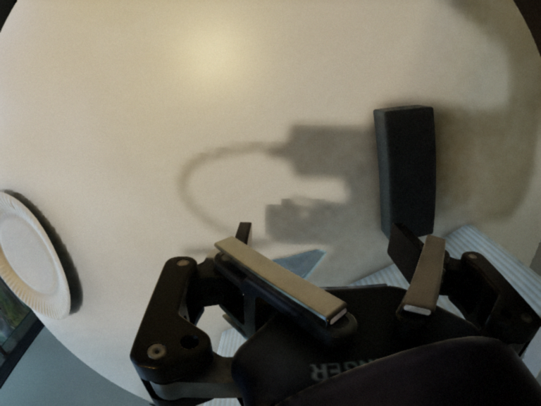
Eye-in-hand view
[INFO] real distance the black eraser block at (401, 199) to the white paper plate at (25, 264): 53 cm.
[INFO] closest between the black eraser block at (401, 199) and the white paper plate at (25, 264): The black eraser block.
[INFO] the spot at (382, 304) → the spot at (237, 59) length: 21 cm.
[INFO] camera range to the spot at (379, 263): 29 cm.
